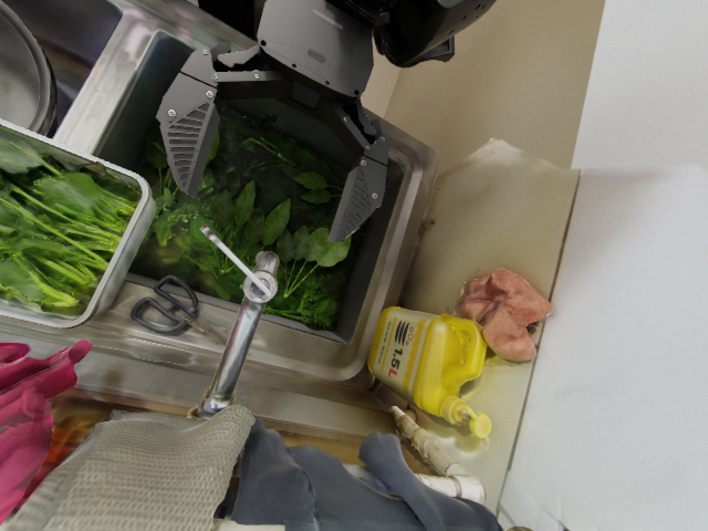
Is the gap between the camera and the spinach plant at (258, 233) smaller than 100 cm? Answer yes or no. -> Yes
the yellow detergent jug at (403, 358) vs pixel (271, 472), which is further away
Answer in a sentence. -> Between the yellow detergent jug at (403, 358) and pixel (271, 472), the more distant from the lens is the yellow detergent jug at (403, 358).
Which of the grey blue towel at (276, 480) or pixel (538, 73) is the shorter distance from the camera? Answer in a sentence. -> Out of the grey blue towel at (276, 480) and pixel (538, 73), closest to the camera is the grey blue towel at (276, 480).
